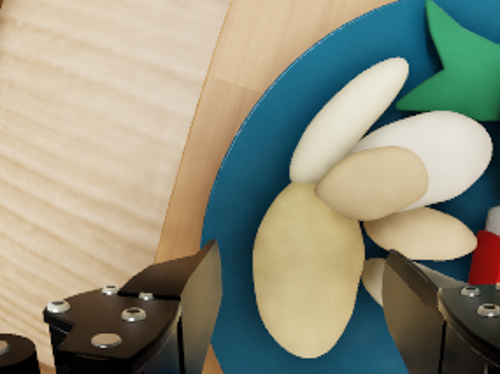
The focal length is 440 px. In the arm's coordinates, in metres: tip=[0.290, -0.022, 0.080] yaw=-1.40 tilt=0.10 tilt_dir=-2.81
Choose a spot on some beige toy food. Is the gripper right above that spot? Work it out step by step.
Beige toy food: at (323, 195)
Where the gripper would land: (298, 244)
Gap right in the picture ~ 0.009 m
Gap up in the picture ~ 0.027 m
Picture right, in the arm's axes = (cos(yaw), sin(yaw)) = (cos(-1.40), sin(-1.40)) = (0.170, -0.985)
Picture up, in the arm's axes = (-sin(yaw), cos(yaw)) = (0.985, 0.170)
Move = gap right * picture right + gap up * picture up = 0.009 * (0.170, -0.985) + 0.027 * (0.985, 0.170) = (0.028, -0.004) m
Goal = tip + move = (0.290, -0.022) + (0.028, -0.004) = (0.318, -0.026) m
Distance to move = sqrt(0.028**2 + (-0.004)**2) = 0.028 m
Lined up (within 0.02 m)? 0.028 >= 0.02, so no
